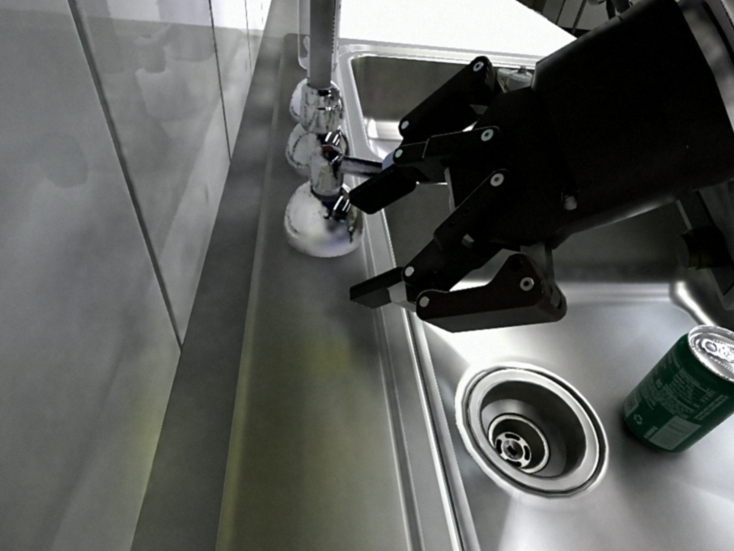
Between the soda can @ (x=668, y=401) and the faucet handle @ (x=324, y=178), the one lying at greater depth is the soda can.
The distance from the soda can @ (x=668, y=401) to the faucet spout @ (x=317, y=4) is 392mm.
Going straight from the spot at pixel (x=384, y=33) to the faucet handle @ (x=324, y=178) covers 610mm.
Measured from the camera, the spot at pixel (x=71, y=518) is 119mm away.
